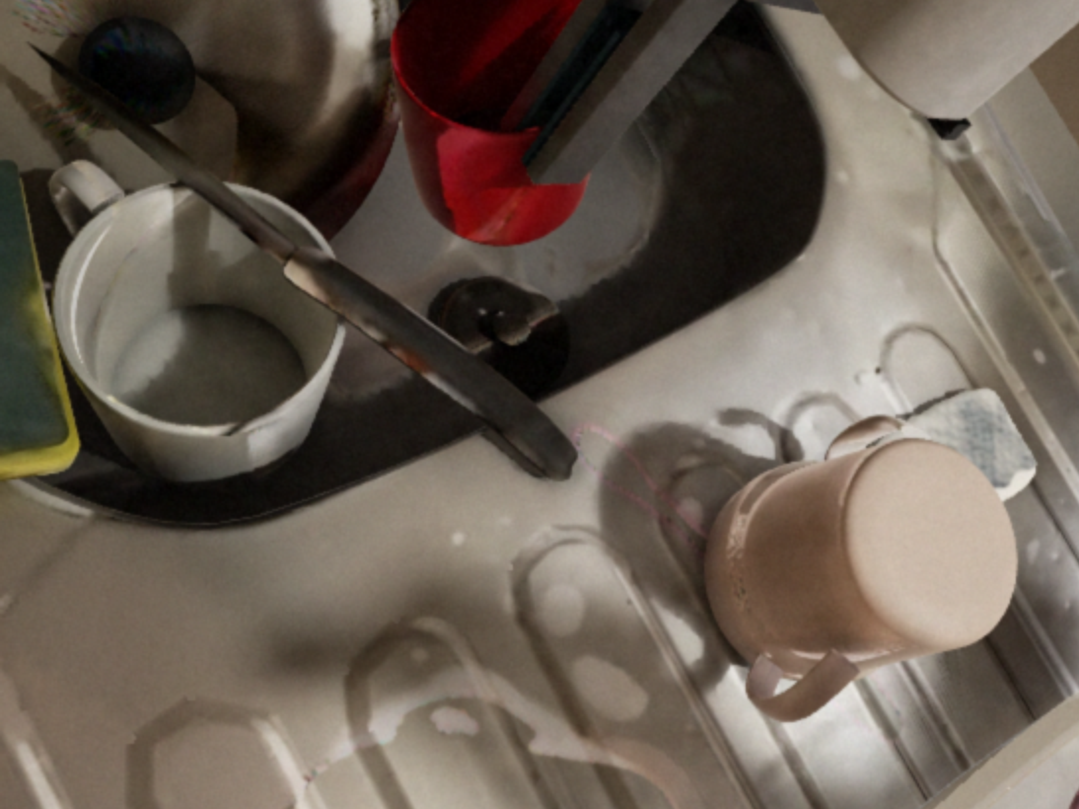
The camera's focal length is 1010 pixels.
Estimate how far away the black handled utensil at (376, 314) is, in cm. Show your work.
True span ~ 21.8 cm
Opposite edges: (59, 74), (573, 463)
Apparent span = sqrt((573 - 59)**2 + (463 - 74)**2) = 645 px
Distance from the camera = focal length * true span / apparent span = 1010 * 21.8 / 645 = 34.1 cm
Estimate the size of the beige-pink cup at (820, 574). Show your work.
True span ~ 11.1 cm
Opposite edges: (716, 621), (997, 495)
Apparent span = sqrt((997 - 716)**2 + (621 - 495)**2) = 308 px
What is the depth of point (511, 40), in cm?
35.0
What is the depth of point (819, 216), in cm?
46.1
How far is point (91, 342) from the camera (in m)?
0.376
